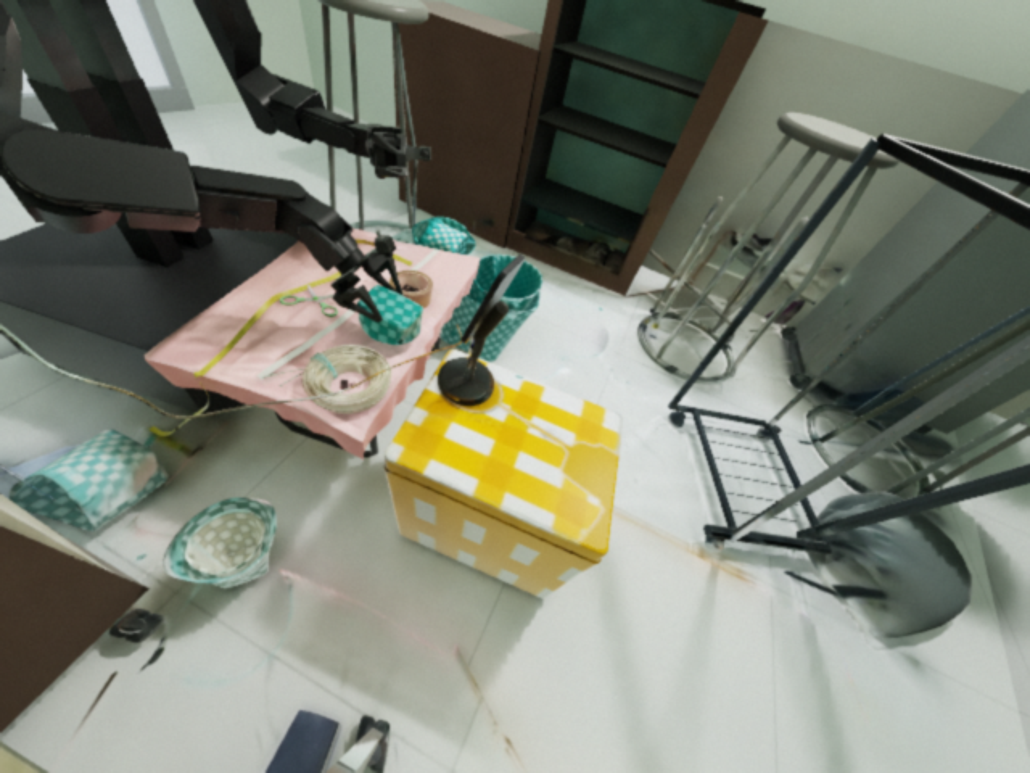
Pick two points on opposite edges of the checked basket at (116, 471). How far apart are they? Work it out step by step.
Actual span: about 15.2 cm
Opposite edges: (68, 452), (109, 520)
Span in the image = sqrt((109 - 68)^2 + (520 - 452)^2) = 79 px
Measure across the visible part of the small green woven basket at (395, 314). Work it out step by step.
Actual span: about 10.8 cm
Opposite edges: (381, 342), (402, 294)
Span in the image = sqrt((402 - 381)^2 + (342 - 294)^2) = 52 px
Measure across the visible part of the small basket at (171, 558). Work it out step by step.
Actual span: about 16.2 cm
Opposite edges: (178, 531), (270, 548)
Span in the image = sqrt((270 - 178)^2 + (548 - 531)^2) = 94 px
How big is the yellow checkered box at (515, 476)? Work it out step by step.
Actual span: about 37.4 cm
Opposite edges: (400, 425), (611, 520)
Span in the image = sqrt((611 - 400)^2 + (520 - 425)^2) = 231 px
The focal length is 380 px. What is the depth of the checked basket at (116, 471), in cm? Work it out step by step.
Depth = focal length * actual span / span in the image = 380 * 15.2 / 79 = 73.1 cm
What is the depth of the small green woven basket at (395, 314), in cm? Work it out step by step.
Depth = focal length * actual span / span in the image = 380 * 10.8 / 52 = 78.9 cm
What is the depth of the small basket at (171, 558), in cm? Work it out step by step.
Depth = focal length * actual span / span in the image = 380 * 16.2 / 94 = 65.5 cm
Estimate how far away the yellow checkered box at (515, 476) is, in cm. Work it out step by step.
Depth = focal length * actual span / span in the image = 380 * 37.4 / 231 = 61.5 cm
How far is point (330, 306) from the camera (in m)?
0.847
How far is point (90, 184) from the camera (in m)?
0.462
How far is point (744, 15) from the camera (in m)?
1.009
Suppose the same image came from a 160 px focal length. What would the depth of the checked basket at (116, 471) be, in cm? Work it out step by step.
Depth = focal length * actual span / span in the image = 160 * 15.2 / 79 = 30.8 cm
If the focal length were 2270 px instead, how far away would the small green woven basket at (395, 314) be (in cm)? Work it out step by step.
Depth = focal length * actual span / span in the image = 2270 * 10.8 / 52 = 471.5 cm
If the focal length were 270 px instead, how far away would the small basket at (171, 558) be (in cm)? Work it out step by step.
Depth = focal length * actual span / span in the image = 270 * 16.2 / 94 = 46.5 cm
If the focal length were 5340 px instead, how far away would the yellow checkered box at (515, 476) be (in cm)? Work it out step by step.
Depth = focal length * actual span / span in the image = 5340 * 37.4 / 231 = 864.6 cm
